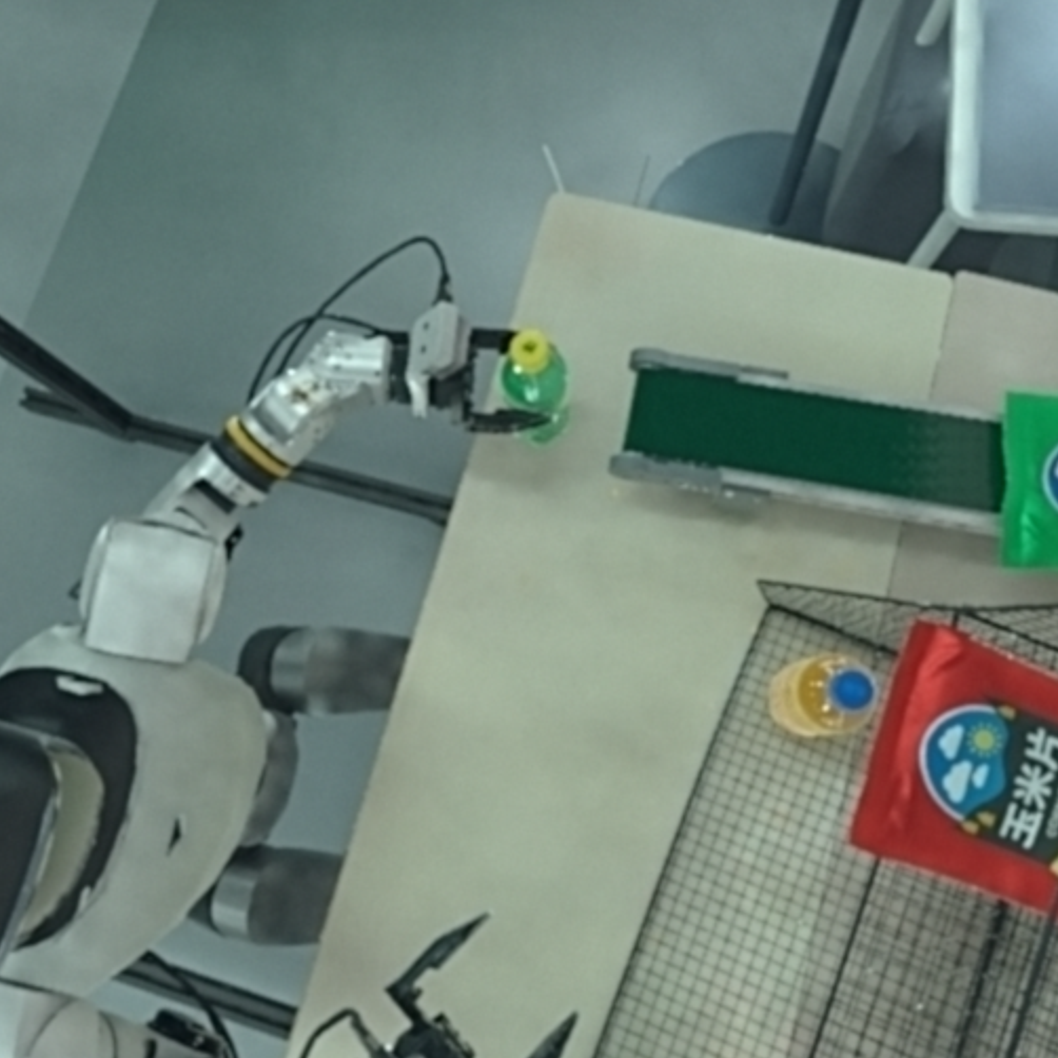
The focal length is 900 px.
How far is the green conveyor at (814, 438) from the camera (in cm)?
79.3
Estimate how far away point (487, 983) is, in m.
0.772
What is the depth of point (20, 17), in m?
1.963
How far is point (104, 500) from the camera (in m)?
1.721
